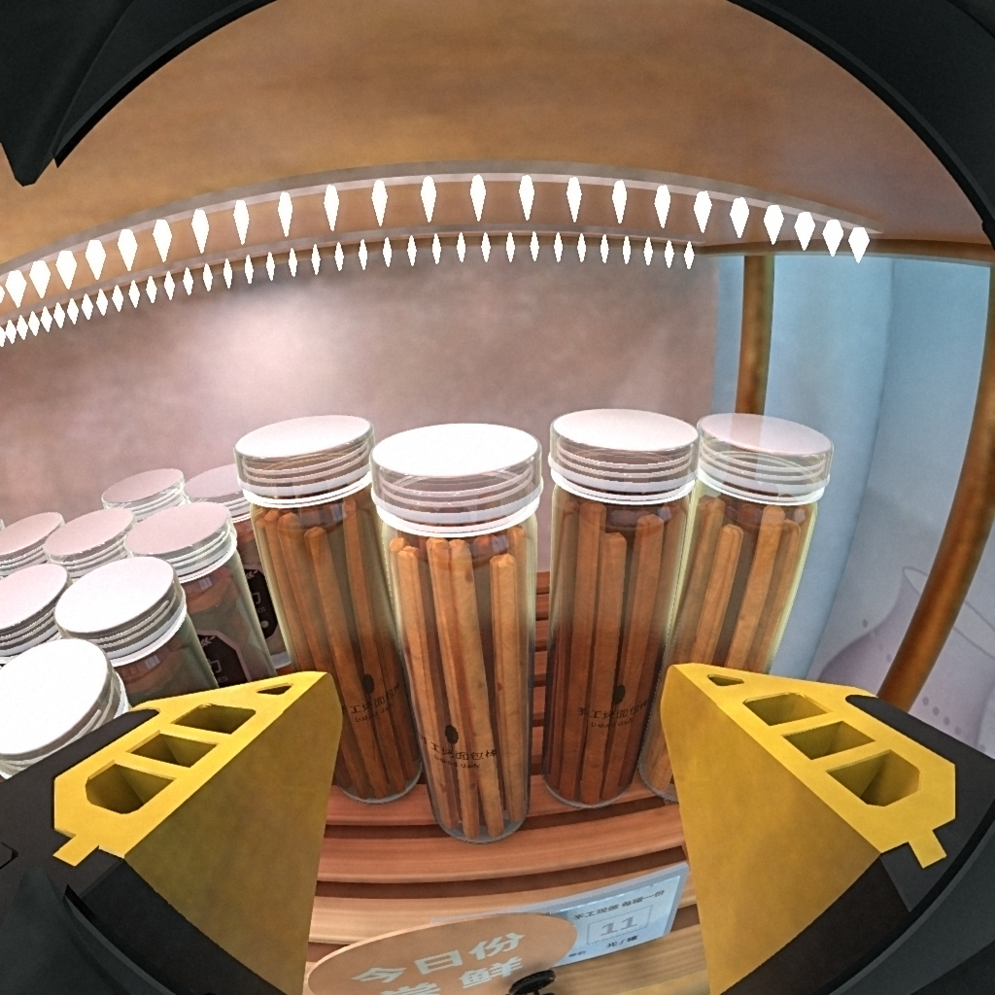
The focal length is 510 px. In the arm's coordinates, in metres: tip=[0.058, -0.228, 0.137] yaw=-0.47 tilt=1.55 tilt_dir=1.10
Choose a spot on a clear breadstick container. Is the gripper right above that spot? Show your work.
Clear breadstick container: at (464, 624)
Going straight down, the gripper lands at: (506, 961)
Gap right in the picture ≈ -0.010 m
Gap up in the picture ≈ 0.059 m
Picture right, in the arm's axes = (cos(yaw), sin(yaw)) = (cos(-0.47), sin(-0.47)) = (0.892, -0.453)
Picture up, in the arm's axes = (-sin(yaw), cos(yaw)) = (0.453, 0.892)
Move = gap right × picture right + gap up × picture up = -0.010 × (0.892, -0.453) + 0.059 × (0.453, 0.892) = (0.018, 0.057) m
New position = tip + move = (0.058, -0.228) + (0.018, 0.057) = (0.076, -0.171) m
Distance to move = √(0.018² + 0.057²) = 0.060 m
Lined up (within 0.02 m)? 0.060 ≥ 0.02, so no
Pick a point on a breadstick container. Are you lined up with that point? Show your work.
Breadstick container: at (629, 537)
Going straight down, the gripper lands at: (506, 961)
Gap right in the picture ≈ 0.045 m
Gap up in the picture ≈ 0.079 m
Picture right, in the arm's axes = (cos(yaw), sin(yaw)) = (cos(-0.47), sin(-0.47)) = (0.892, -0.453)
Picture up, in the arm's axes = (-sin(yaw), cos(yaw)) = (0.453, 0.892)
Move = gap right × picture right + gap up × picture up = 0.045 × (0.892, -0.453) + 0.079 × (0.453, 0.892) = (0.076, 0.050) m
New position = tip + move = (0.058, -0.228) + (0.076, 0.050) = (0.134, -0.178) m
Distance to move = √(0.076² + 0.050²) = 0.091 m
Lined up (within 0.02 m)? 0.091 ≥ 0.02, so no
